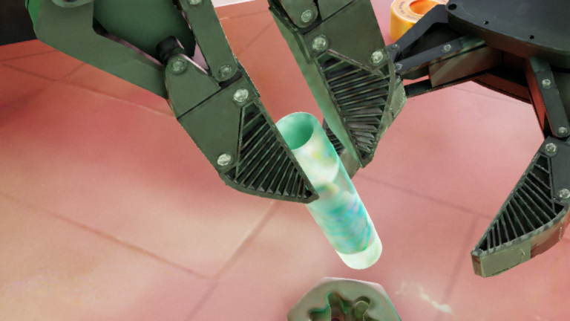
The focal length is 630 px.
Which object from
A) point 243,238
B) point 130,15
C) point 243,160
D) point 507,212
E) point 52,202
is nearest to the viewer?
point 130,15

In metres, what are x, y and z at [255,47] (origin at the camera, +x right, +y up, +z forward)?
(-0.026, 0.100, 0.554)

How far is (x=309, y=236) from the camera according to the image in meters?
0.39

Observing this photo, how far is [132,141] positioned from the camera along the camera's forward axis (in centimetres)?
46.6

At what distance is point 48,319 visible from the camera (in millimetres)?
353

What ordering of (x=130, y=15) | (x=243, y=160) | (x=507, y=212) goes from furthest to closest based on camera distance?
1. (x=507, y=212)
2. (x=243, y=160)
3. (x=130, y=15)

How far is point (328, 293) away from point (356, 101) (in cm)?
14.5

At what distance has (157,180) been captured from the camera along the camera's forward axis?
432 mm

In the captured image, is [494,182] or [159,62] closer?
[159,62]

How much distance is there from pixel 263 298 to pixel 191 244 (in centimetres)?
6.2

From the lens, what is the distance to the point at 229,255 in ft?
1.24

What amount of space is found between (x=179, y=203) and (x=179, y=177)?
0.03 m

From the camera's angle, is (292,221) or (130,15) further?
(292,221)

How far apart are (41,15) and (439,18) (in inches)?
10.08

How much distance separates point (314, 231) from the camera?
38.9 cm

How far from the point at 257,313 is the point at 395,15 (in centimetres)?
29.7

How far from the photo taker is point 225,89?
0.18m

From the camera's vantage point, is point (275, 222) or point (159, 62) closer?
point (159, 62)

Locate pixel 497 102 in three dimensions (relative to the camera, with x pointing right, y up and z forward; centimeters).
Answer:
(16.1, 4.3, 47.4)

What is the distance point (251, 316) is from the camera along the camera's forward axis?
13.62 inches

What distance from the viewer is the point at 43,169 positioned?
448 millimetres

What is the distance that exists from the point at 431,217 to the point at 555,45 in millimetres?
133

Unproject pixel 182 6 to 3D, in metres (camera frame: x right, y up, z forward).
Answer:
(-0.026, 0.039, 0.160)
